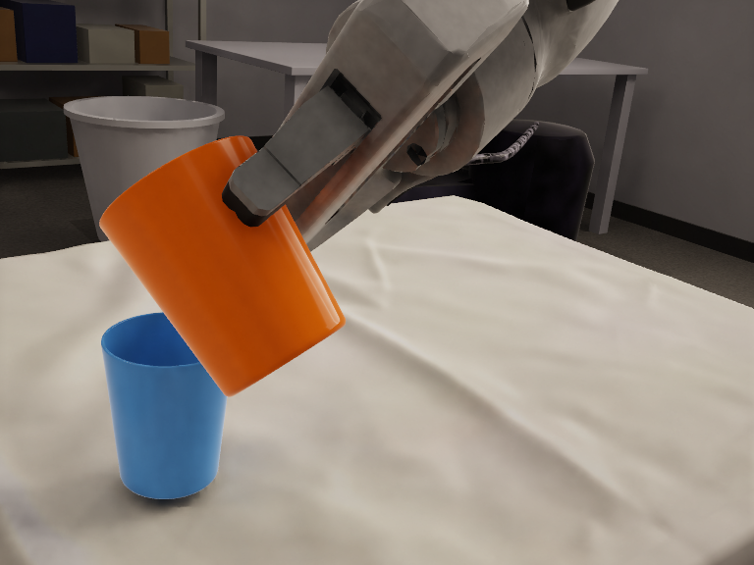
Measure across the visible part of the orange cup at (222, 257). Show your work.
Actual size: about 7.8 cm
Endpoints: (163, 164), (288, 362)
Size in pixels = sqrt((288 - 163)^2 + (362 - 164)^2) = 234 px
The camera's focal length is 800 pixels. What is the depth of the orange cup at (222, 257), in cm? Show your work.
Depth = focal length * actual size / size in pixels = 800 * 7.8 / 234 = 26.7 cm
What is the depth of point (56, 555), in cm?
36.1
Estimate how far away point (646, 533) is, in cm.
41.5
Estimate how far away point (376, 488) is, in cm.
43.3
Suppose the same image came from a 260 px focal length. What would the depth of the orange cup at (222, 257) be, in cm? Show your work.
Depth = focal length * actual size / size in pixels = 260 * 7.8 / 234 = 8.7 cm
